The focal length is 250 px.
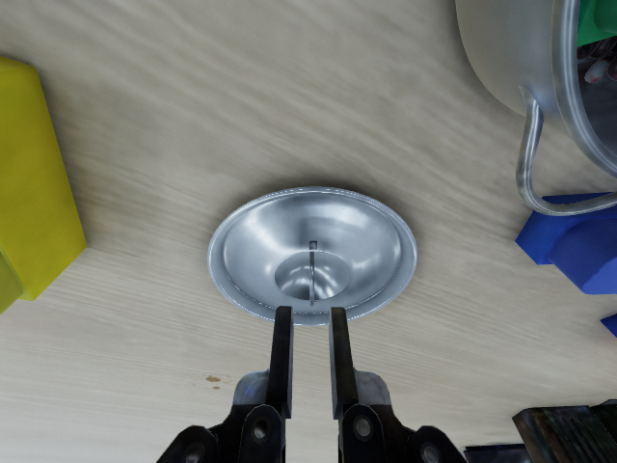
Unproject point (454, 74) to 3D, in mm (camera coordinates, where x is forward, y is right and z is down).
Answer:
(92, 54, -58)

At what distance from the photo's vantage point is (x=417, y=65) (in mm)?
90

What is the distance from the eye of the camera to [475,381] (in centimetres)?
27.8

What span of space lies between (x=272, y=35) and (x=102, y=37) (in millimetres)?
58

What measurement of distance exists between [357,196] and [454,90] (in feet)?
0.18

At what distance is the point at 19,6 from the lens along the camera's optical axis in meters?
0.08

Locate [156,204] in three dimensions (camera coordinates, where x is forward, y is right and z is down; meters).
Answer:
(0.128, -0.078, -0.014)

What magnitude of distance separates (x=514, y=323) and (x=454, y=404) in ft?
0.66

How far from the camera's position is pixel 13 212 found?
0.318 ft

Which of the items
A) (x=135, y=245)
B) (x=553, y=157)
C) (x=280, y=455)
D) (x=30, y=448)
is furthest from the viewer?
(x=30, y=448)

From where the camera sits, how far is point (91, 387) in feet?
0.93

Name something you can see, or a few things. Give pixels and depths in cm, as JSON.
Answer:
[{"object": "pot lid", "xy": [373, 248], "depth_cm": 13.8}]

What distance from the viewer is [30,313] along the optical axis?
0.19 metres

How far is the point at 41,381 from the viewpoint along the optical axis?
273 mm

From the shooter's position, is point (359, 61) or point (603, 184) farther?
point (603, 184)

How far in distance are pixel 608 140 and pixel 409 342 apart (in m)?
0.19

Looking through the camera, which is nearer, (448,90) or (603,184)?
(448,90)

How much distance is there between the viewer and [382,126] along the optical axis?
0.10 meters
